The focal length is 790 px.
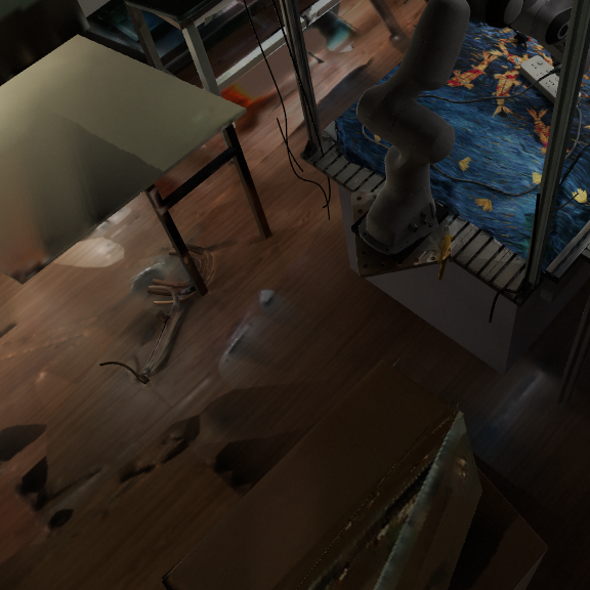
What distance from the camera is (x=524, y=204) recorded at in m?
2.109

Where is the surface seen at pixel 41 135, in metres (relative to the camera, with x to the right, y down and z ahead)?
(-0.815, -0.516, 2.658)

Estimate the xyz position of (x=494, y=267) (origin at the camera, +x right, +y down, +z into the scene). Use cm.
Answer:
(52.4, -7.2, 202.5)

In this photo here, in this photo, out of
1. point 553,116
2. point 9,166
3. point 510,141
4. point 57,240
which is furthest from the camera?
point 9,166

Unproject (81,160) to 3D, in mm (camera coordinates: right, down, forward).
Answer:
(-668, -425, 2574)

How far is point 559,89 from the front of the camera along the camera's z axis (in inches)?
53.93

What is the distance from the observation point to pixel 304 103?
218.2cm

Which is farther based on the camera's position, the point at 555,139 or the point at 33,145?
the point at 33,145

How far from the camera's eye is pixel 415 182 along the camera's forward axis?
6.298 feet

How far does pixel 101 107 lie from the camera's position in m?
2.682

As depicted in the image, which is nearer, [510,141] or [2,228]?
[510,141]

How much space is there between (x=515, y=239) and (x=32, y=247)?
55.58 inches

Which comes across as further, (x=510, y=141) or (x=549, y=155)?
(x=510, y=141)

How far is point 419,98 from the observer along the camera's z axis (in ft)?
7.748

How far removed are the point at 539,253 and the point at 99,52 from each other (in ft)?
5.777

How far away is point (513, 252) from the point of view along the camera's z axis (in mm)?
2039

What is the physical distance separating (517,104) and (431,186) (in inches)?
15.53

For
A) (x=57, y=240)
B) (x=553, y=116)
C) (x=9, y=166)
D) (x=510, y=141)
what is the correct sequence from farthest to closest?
(x=9, y=166) → (x=57, y=240) → (x=510, y=141) → (x=553, y=116)

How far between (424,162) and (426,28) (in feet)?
0.958

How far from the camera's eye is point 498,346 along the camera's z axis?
241.3cm

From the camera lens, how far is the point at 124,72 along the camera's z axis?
275.1 cm

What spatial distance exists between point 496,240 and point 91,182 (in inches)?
49.73

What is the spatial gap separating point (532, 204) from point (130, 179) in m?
1.221
